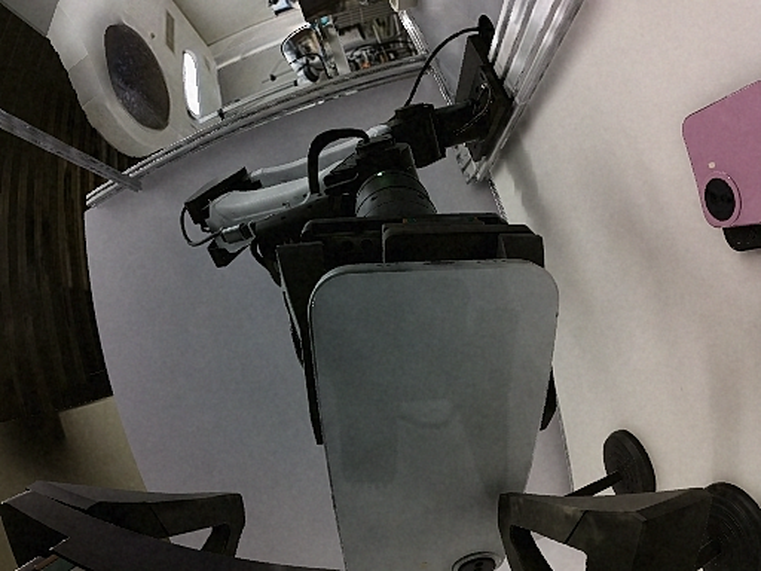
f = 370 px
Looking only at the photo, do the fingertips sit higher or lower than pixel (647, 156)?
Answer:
lower
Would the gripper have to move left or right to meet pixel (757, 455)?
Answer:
right
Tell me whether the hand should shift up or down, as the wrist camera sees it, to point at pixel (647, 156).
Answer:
up
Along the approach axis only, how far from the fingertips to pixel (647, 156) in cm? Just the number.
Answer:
9.5
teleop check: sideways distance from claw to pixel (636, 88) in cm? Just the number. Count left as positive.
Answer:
-19.7
